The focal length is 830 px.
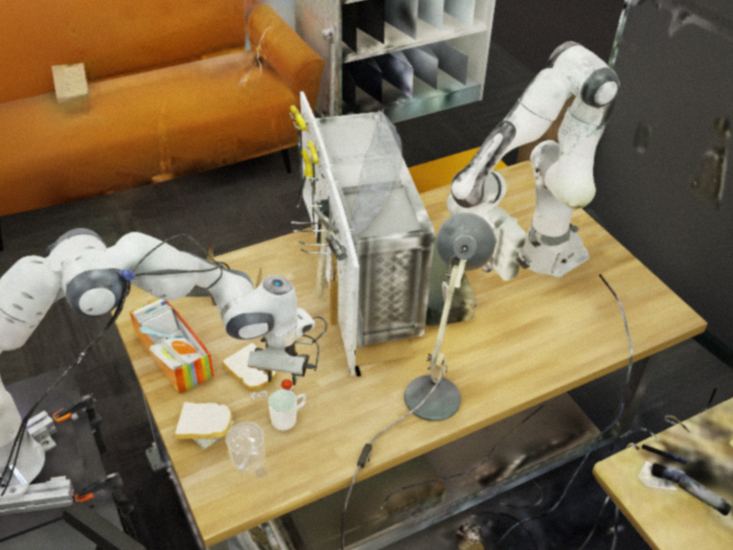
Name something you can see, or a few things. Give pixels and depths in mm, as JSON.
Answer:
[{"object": "translucent plastic sheet", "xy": [377, 177], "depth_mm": 2244}, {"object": "desk lamp", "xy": [474, 243], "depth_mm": 1913}, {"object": "white cylindrical container", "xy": [283, 409], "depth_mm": 2172}, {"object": "red box", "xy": [196, 368], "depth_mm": 2196}]

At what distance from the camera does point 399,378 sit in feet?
7.45

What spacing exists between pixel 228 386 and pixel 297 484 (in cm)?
36.2

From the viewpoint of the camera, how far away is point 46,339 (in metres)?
3.33

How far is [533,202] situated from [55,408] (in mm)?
1654

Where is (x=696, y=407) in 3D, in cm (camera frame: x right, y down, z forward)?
(125.0, 50.3, 315.1)

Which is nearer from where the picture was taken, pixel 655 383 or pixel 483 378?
pixel 483 378

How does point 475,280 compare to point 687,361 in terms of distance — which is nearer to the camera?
point 475,280

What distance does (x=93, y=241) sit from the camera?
169.1 centimetres

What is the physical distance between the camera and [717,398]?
10.455ft

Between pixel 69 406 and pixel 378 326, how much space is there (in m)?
0.84

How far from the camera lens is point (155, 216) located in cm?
390.1

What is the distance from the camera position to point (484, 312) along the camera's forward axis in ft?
8.06

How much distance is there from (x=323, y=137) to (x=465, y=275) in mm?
581

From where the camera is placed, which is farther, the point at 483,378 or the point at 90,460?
the point at 483,378

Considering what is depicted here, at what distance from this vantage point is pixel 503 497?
2.85 meters

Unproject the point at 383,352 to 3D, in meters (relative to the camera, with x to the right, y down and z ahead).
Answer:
(0.048, 0.217, 2.332)

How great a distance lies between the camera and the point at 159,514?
2.77 metres
